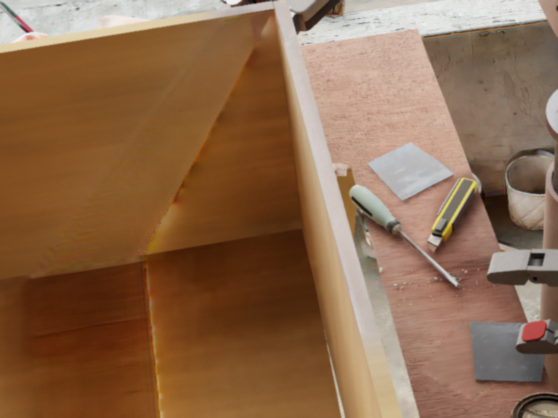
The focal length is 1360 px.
(1) Identify whichever of the thin square sheet located at [410, 163] and point [527, 335] lies farther from the camera.
1: point [527, 335]
2: the thin square sheet located at [410, 163]
Solution: 2
(2) What's the depth to point [65, 14]?
1: 24 ft
2: 48 ft
3: 6 ft
4: 12 ft
Solution: 4
(3) From the camera's point of view, which is nearer: point [110, 5] or point [554, 226]?
1: point [110, 5]
2: point [554, 226]
Solution: 2
(4) How much distance separates the camera from point [28, 36]?
1: 9 ft
2: 20 ft
Solution: 1
(5) If you measured straight from point [65, 14] to point [554, 226] with a ruler, what would you get?
1: 7 ft
2: 14 ft
Solution: 1
(6) Out of point [160, 11] and point [506, 169], which one is the farther away?
1: point [506, 169]
2: point [160, 11]
Solution: 2
